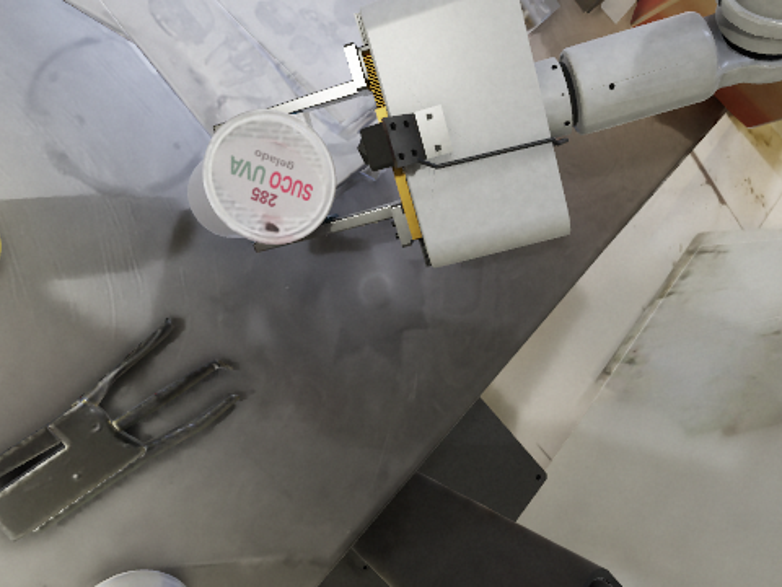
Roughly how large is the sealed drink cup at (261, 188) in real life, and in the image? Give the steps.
True span ≈ 7.4 cm
Edges: (256, 241), (269, 109)
Apparent span = √((269 - 256)² + (241 - 109)²) = 133 px
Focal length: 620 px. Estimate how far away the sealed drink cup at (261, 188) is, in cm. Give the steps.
Distance = focal length · true span / apparent span = 620 · 7.4 / 133 = 34.5 cm
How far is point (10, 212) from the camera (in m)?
0.418
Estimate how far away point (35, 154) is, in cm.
42.6
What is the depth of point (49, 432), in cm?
41.2
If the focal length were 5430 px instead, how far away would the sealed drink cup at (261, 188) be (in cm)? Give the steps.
Distance = focal length · true span / apparent span = 5430 · 7.4 / 133 = 302.1 cm
